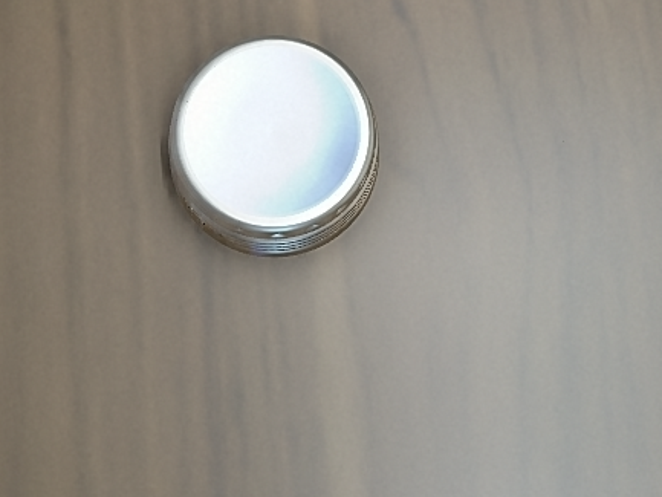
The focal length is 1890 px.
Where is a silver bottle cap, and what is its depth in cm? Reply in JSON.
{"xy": [306, 173], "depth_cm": 34.3}
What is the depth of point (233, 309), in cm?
35.4
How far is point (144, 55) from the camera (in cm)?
36.8
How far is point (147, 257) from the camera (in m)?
0.357
